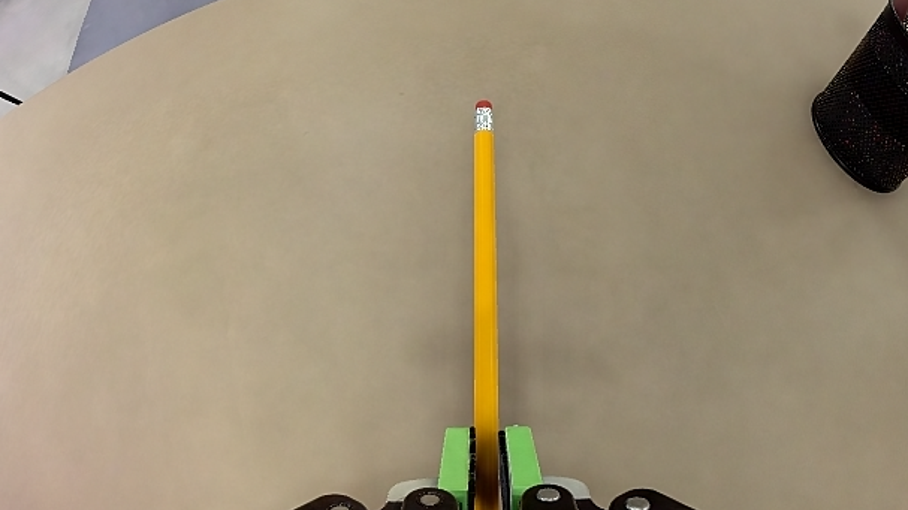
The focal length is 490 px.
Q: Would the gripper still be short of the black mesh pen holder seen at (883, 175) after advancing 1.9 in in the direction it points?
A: yep
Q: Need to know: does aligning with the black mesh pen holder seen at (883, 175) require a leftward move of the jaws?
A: nope
